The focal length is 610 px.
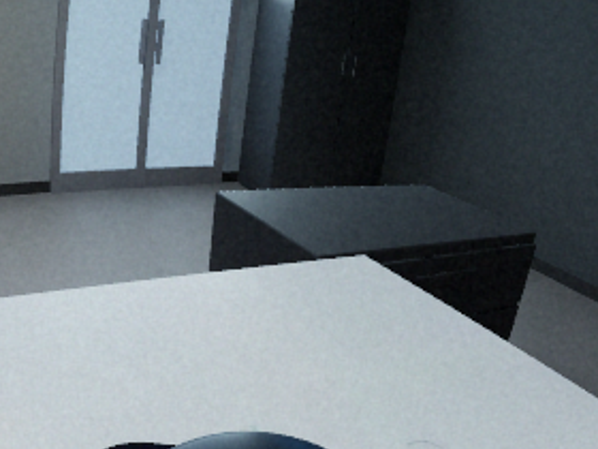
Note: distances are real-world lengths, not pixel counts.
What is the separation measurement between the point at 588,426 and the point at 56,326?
70.4 centimetres

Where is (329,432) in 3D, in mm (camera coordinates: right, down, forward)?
(33, 221, 626)

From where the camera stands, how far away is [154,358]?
720mm

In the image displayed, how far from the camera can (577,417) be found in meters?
0.705

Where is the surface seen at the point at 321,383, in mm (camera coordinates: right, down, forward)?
(27, 191, 718)

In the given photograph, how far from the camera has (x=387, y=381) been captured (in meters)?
0.742

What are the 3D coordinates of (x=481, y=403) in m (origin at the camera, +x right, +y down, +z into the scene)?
(0.229, 0.220, 0.718)

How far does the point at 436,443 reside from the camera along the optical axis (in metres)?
0.628

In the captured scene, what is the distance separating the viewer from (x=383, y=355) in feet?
2.639

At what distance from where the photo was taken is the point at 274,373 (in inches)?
28.64

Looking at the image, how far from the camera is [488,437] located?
2.129 feet

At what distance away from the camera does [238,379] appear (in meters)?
0.703

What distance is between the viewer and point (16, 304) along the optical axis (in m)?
0.793
